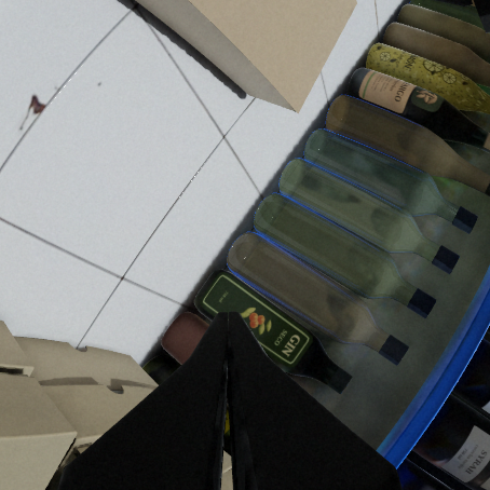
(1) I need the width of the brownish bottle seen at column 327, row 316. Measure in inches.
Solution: 2.7 inches.
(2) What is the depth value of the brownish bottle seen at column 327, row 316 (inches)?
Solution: 19.3 inches.
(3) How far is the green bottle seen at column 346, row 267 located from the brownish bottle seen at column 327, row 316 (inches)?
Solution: 2.8 inches.
